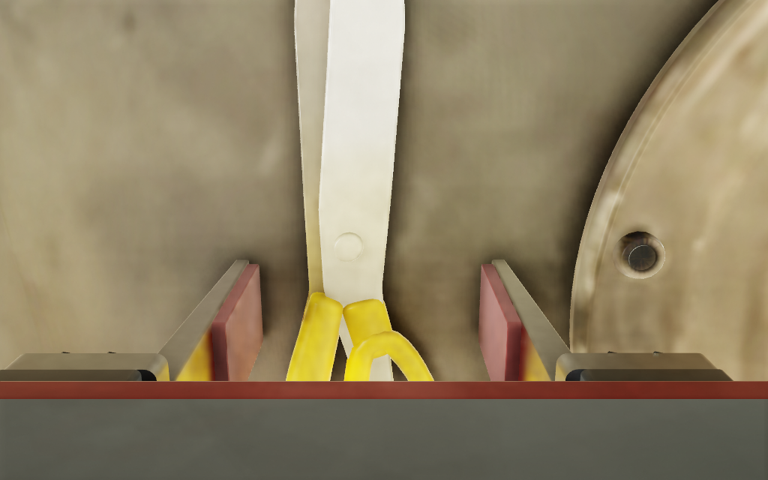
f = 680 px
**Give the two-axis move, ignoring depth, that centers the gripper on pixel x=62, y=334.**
90 millimeters to the left; 12 millimeters down

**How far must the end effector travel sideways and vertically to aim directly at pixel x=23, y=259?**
99 millimeters to the left; 10 millimeters up

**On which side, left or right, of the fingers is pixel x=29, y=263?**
Left

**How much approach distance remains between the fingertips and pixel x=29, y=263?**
7 millimeters

